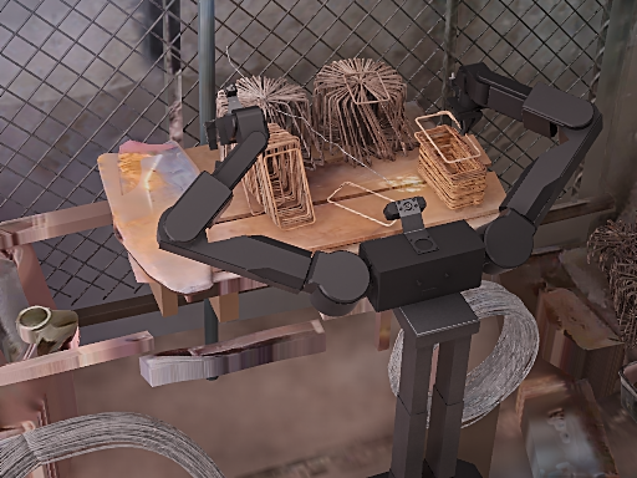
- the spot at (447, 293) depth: 9 feet.
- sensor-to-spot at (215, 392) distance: 14 feet.
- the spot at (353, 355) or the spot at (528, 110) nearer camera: The spot at (528, 110).
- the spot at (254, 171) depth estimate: 11 feet.
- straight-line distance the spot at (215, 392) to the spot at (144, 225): 4 feet.
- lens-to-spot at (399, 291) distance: 9 feet.
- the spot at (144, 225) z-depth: 10 feet.
